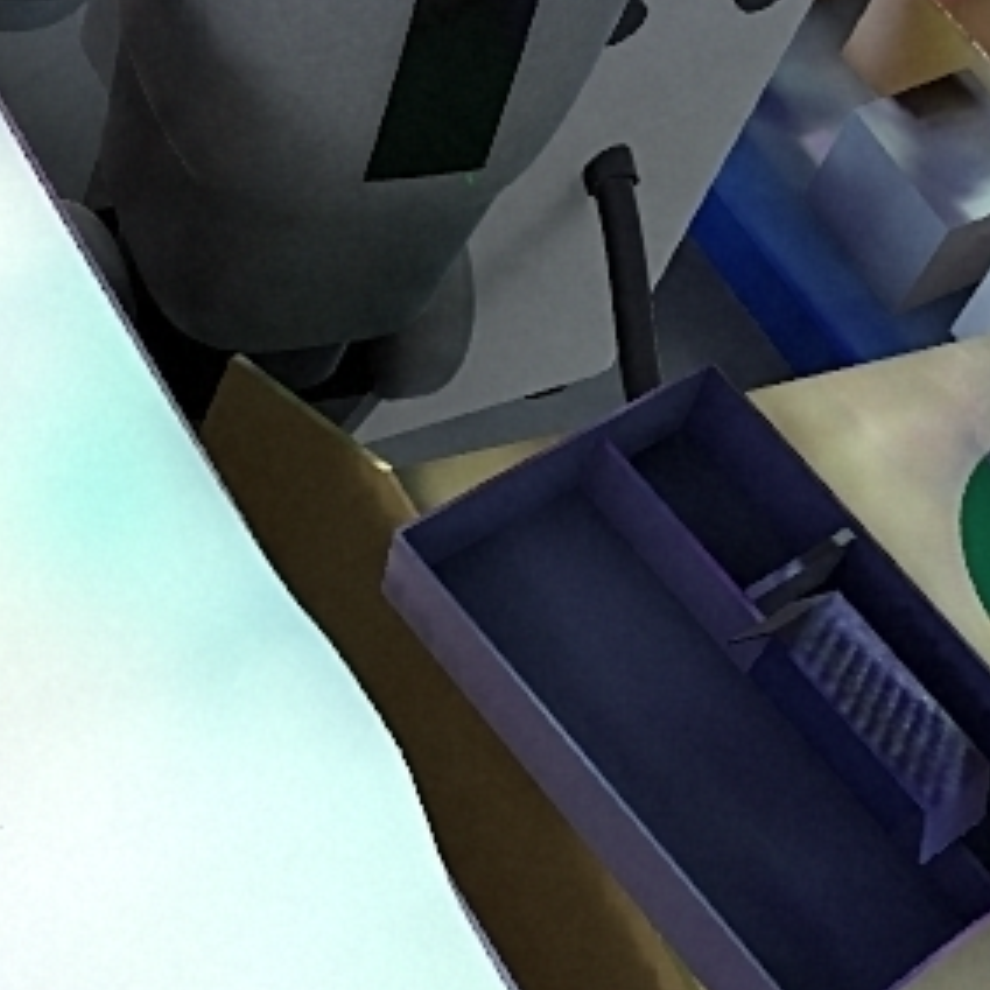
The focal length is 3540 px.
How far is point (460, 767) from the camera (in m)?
1.531
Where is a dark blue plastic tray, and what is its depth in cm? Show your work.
Location: (659, 533)
Endpoints: (544, 448), (951, 948)
Size in pixels = sqrt((951 - 544)^2 + (948 - 448)^2) = 645 px
Real size ≈ 27.1 cm
Depth = focal length * real size / size in pixels = 3540 * 27.1 / 645 = 148.7 cm
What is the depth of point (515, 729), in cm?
142.7
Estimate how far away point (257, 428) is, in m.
1.612
